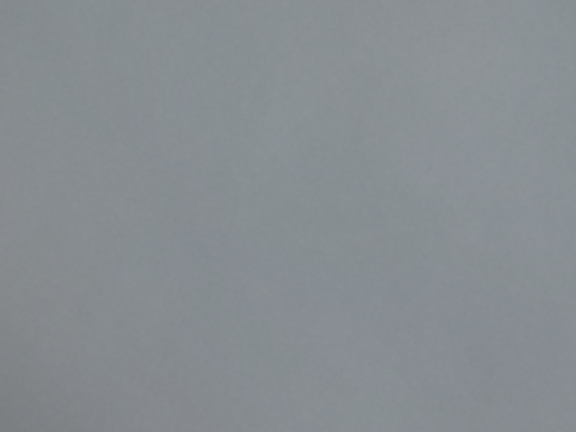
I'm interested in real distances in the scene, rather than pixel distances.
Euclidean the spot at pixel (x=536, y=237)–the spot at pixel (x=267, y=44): 0.2 m.
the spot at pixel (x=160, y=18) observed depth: 2.6 m.
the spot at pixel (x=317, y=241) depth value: 2.5 m.
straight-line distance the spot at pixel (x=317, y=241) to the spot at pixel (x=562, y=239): 0.2 m.
